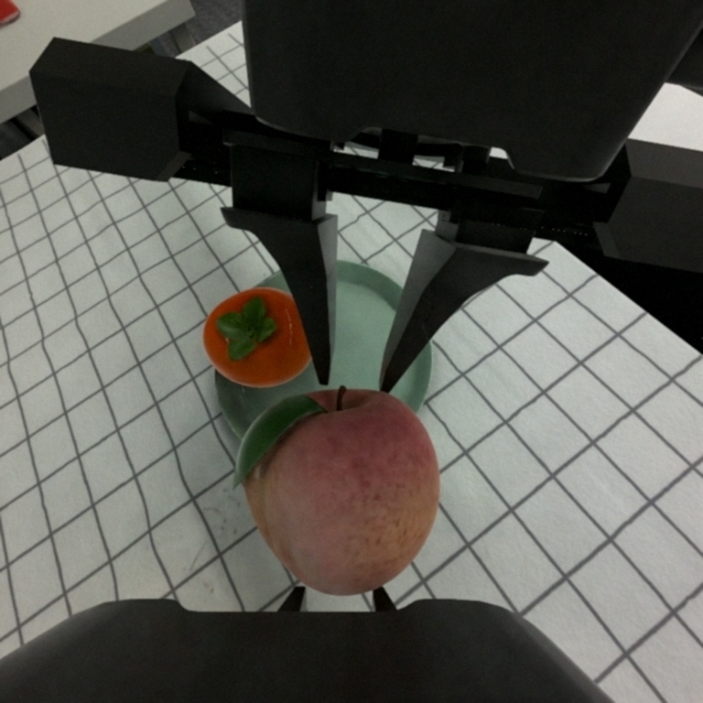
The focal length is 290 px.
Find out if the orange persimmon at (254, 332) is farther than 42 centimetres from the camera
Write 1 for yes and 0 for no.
0

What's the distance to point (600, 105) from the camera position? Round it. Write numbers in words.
Three centimetres

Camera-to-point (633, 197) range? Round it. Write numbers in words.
Seven centimetres

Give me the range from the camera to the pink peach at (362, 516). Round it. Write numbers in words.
Nine centimetres

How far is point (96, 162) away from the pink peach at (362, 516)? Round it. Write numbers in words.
Twelve centimetres

